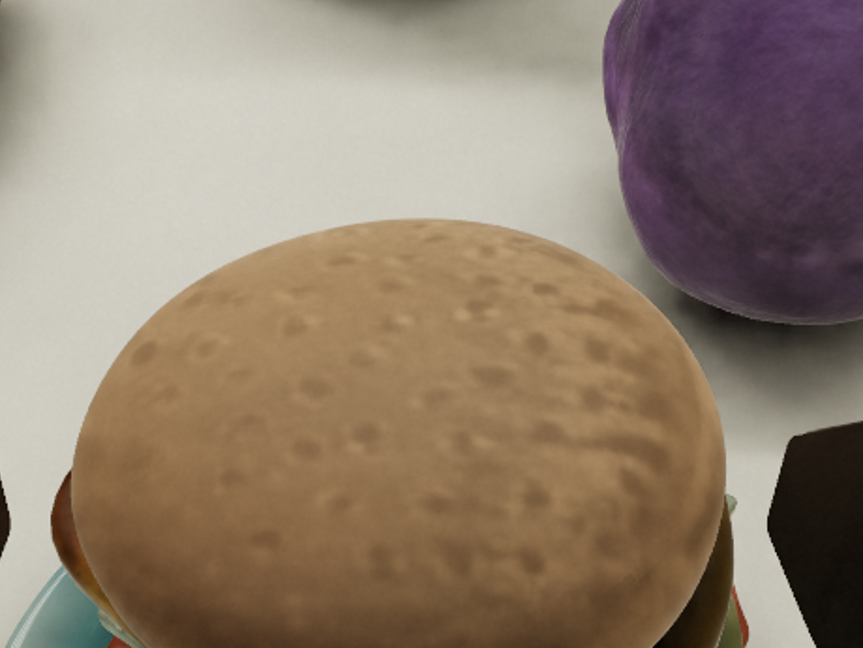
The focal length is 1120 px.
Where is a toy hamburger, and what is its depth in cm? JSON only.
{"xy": [413, 628], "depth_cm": 9.8}
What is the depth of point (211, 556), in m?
0.102
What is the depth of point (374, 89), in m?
0.270
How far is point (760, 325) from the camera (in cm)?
20.9
